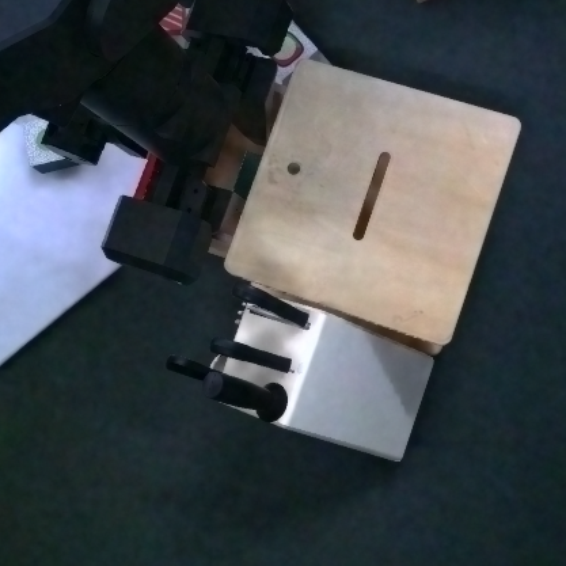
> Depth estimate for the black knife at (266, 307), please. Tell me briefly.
Depth: 47 cm.
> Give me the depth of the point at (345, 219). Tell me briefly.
Depth: 52 cm.
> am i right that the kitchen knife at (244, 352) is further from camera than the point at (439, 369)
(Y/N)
N
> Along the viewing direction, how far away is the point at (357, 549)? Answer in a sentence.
That's 60 cm.
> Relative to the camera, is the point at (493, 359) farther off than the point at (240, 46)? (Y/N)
Y
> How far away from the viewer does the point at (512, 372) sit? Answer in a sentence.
Its depth is about 60 cm.
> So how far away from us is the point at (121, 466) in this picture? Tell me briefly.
Estimated at 63 cm.
